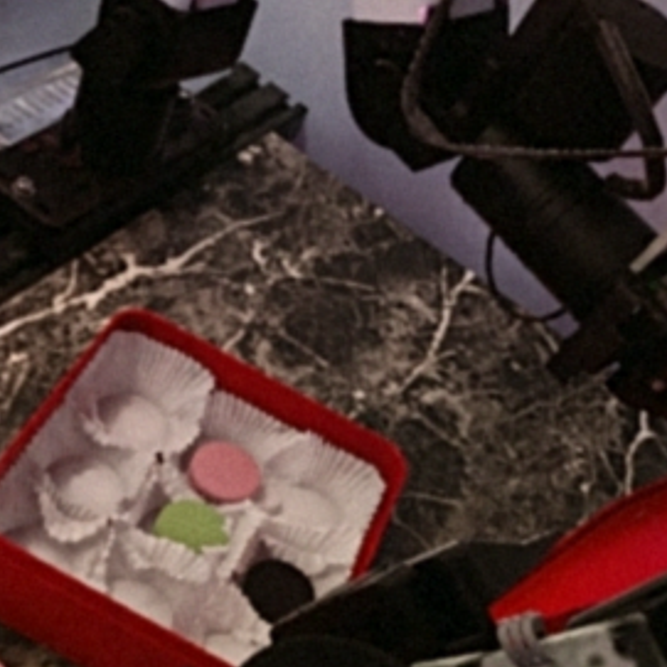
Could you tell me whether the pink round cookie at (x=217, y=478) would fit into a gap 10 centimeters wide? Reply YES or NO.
YES
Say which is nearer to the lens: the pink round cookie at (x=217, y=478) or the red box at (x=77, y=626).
the red box
